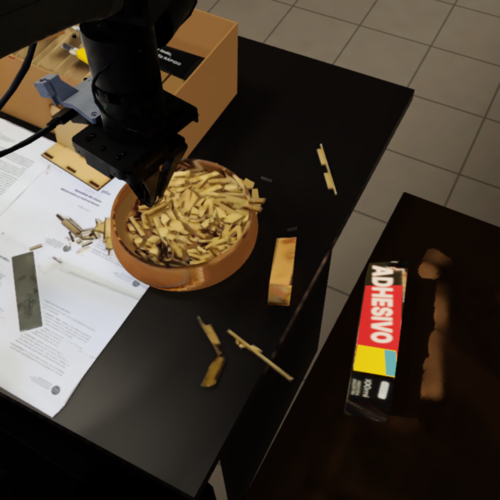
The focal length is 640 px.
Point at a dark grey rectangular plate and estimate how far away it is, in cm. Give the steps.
Location: (22, 276)
Opposite edges: (15, 293), (38, 290)
Size in the image = √((38 - 15)² + (293 - 290)²) = 23 px
Real size ≈ 2.4 cm
Depth = focal length × real size / size in the image = 640 × 2.4 / 23 = 66.8 cm
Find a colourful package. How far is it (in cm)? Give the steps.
Location: (370, 333)
Opposite edges: (366, 418), (390, 261)
Size in the image = √((390 - 366)² + (418 - 261)²) = 159 px
Real size ≈ 18.9 cm
Depth = focal length × real size / size in the image = 640 × 18.9 / 159 = 76.1 cm
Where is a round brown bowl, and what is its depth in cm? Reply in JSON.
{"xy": [209, 268], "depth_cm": 65.4}
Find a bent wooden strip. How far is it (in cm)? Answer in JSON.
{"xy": [213, 367], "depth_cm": 63.0}
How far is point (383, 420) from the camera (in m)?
0.688
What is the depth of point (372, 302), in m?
0.735
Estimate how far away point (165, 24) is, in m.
0.534
